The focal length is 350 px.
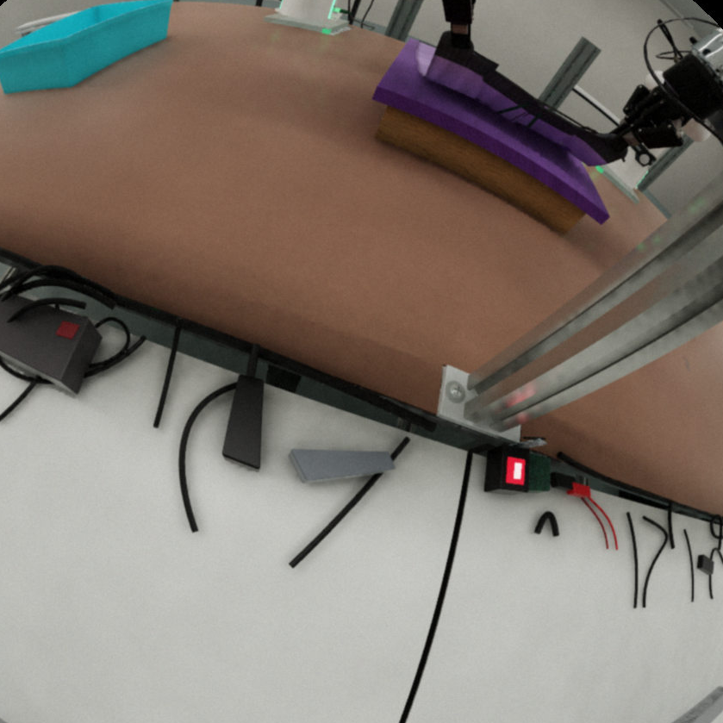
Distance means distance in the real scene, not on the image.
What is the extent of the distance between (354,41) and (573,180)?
71.7 centimetres

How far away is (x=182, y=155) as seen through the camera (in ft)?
0.995

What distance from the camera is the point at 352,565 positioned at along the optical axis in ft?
0.675

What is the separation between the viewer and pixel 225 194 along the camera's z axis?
29.4 centimetres

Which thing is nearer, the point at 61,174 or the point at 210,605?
the point at 210,605

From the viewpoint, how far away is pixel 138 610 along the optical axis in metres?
0.150

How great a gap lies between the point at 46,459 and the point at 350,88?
0.653 m

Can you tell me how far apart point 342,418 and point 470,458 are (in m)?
0.111

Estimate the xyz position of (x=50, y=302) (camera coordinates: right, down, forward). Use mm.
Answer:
(-211, -45, 174)

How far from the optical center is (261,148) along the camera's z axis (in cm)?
33.9

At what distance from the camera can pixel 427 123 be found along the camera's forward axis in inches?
14.96

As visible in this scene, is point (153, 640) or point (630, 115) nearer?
point (153, 640)

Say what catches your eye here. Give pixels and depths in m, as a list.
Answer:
- small black box (532, 469): 0.261 m
- power brick (34, 343): 0.169 m
- grey block (360, 465): 0.217 m
- cloth (489, 86): 0.341 m
- blue bin (137, 42): 0.397 m

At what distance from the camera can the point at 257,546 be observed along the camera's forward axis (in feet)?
0.636

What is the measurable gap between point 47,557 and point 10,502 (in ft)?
0.159

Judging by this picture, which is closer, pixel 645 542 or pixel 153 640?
pixel 153 640

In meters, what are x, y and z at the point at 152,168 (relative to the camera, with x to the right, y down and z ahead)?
(-0.213, -0.204, 0.284)

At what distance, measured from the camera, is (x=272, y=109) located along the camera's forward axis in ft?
1.271
